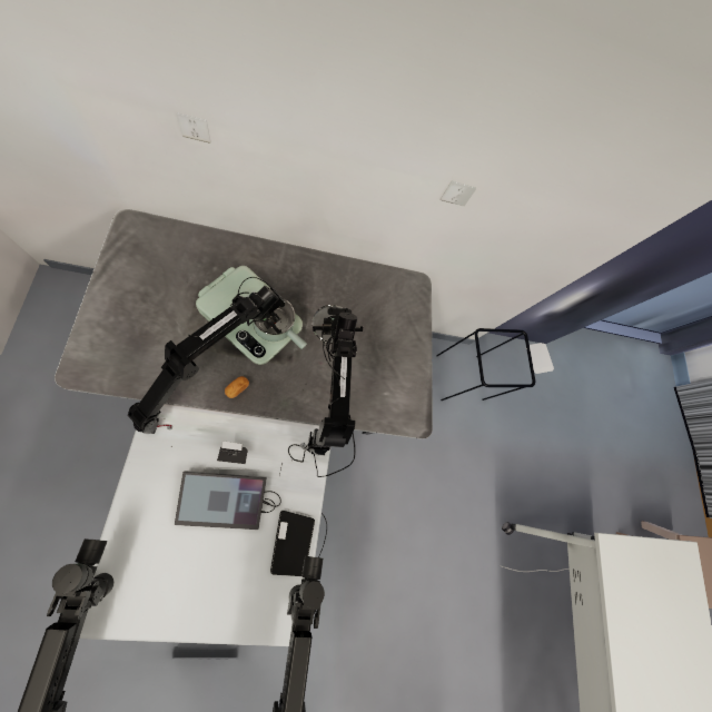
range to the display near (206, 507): 1.21 m
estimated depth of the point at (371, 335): 1.59 m
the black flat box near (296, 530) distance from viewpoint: 1.27 m
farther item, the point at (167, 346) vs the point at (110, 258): The point at (110, 258)
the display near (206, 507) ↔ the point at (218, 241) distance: 1.05 m
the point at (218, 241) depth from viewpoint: 1.54 m
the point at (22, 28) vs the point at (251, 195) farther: The point at (251, 195)
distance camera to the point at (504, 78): 0.89 m
